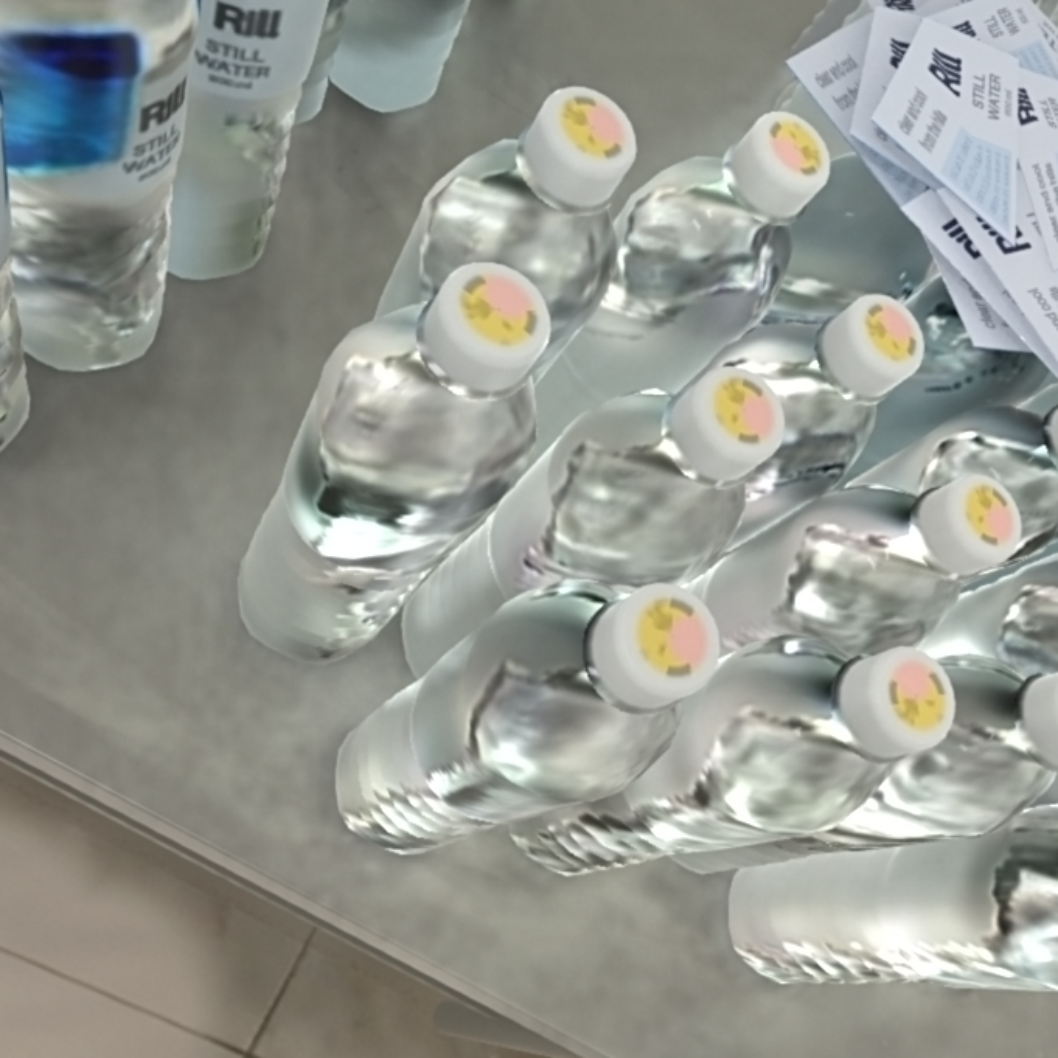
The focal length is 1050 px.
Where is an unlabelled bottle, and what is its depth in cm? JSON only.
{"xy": [462, 368], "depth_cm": 25.4}
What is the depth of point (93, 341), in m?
0.413
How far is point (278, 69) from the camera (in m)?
0.365
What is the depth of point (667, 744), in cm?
29.2
